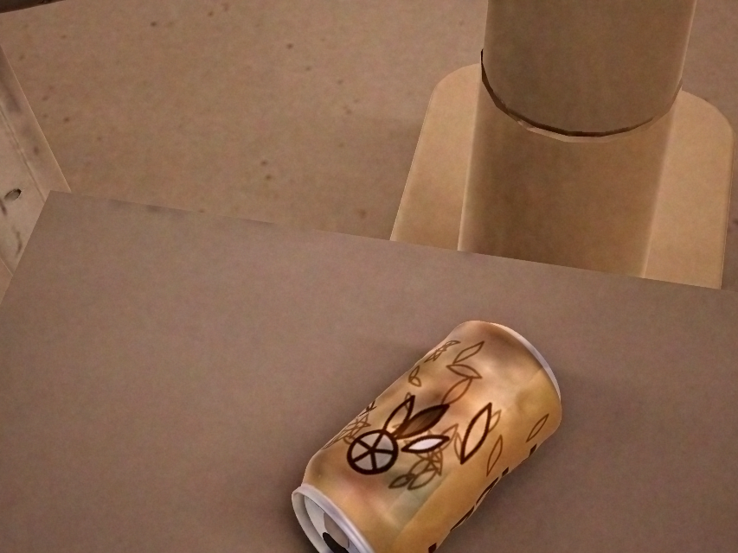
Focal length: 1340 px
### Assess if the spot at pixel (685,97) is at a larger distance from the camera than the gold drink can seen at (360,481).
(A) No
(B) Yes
B

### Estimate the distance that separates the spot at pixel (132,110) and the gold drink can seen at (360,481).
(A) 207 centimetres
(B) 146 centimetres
B

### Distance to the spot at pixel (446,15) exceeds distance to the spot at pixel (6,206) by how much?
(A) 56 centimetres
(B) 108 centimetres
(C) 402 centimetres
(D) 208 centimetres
B

